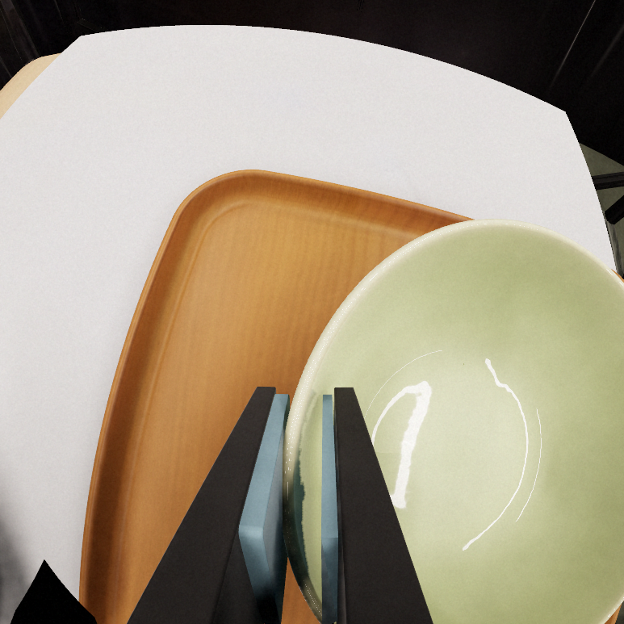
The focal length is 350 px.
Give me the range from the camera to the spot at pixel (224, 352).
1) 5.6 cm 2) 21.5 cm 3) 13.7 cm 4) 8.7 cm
3
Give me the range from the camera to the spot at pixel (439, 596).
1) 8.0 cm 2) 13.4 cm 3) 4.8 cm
1
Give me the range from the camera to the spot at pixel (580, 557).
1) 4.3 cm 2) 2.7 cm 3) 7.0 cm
3
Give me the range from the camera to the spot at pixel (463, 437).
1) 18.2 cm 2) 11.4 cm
2
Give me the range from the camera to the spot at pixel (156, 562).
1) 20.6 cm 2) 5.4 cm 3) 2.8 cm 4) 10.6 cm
4
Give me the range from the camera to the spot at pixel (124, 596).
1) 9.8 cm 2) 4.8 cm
1
